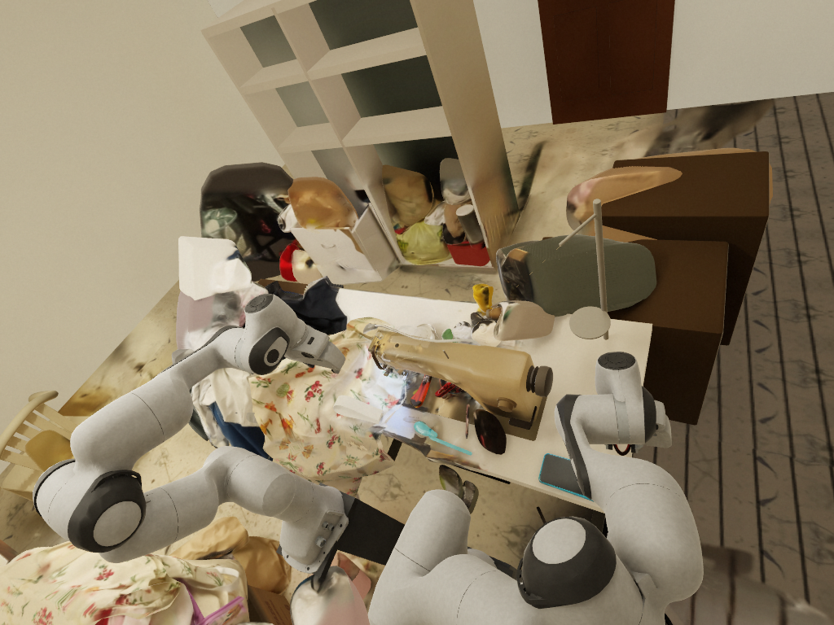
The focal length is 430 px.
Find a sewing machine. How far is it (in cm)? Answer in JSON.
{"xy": [473, 372], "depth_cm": 108.9}
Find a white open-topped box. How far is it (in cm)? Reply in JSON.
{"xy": [343, 246], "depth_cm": 258.0}
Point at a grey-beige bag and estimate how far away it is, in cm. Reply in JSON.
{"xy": [520, 320], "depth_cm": 128.0}
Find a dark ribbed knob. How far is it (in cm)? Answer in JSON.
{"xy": [538, 383], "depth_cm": 101.9}
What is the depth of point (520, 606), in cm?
52.0
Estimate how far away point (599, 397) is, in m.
0.84
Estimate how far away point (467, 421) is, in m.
1.25
